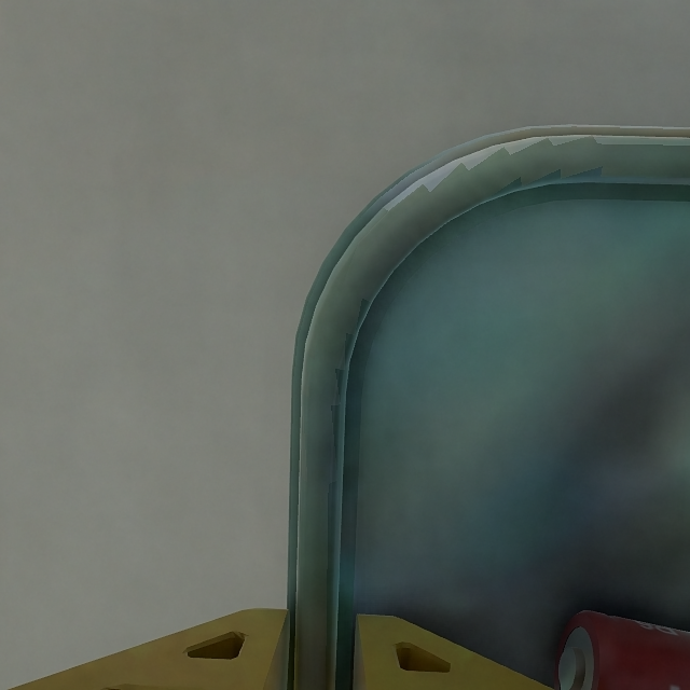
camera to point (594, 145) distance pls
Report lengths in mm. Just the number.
77
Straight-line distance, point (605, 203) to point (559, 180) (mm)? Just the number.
8
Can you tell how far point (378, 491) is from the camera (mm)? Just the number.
92
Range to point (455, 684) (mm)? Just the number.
75
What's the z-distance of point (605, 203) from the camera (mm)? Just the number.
85
